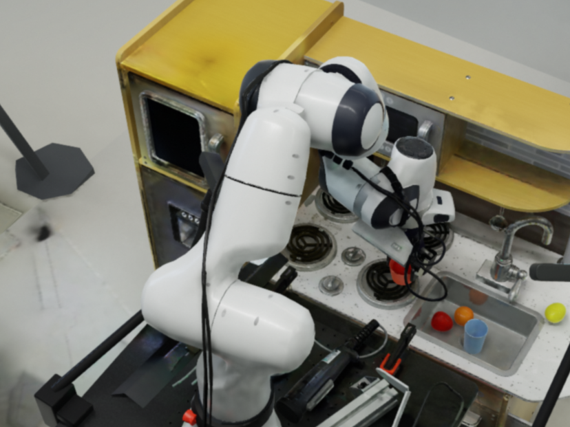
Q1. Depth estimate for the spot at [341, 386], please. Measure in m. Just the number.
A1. 1.78

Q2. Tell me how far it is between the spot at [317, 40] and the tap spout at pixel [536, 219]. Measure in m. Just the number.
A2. 0.57

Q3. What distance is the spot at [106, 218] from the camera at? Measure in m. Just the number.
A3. 3.06

